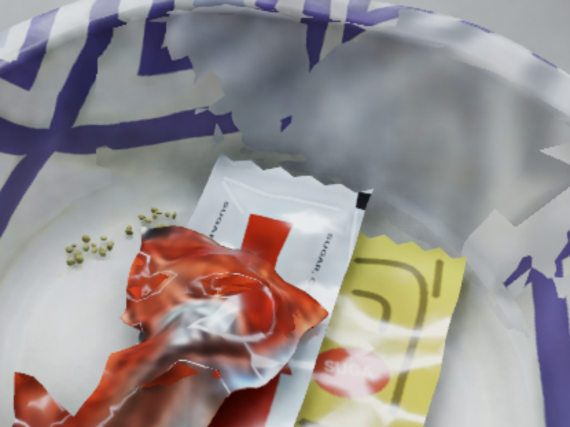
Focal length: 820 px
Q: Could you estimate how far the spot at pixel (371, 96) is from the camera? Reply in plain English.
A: Around 7.1 inches.
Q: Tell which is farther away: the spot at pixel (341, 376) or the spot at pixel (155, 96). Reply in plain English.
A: The farther one is the spot at pixel (155, 96).
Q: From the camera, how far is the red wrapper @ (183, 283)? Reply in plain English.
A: Depth: 5.9 inches.
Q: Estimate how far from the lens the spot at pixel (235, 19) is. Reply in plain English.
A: About 6.9 inches from the camera.
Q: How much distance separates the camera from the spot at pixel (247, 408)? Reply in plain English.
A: Approximately 5.6 inches.
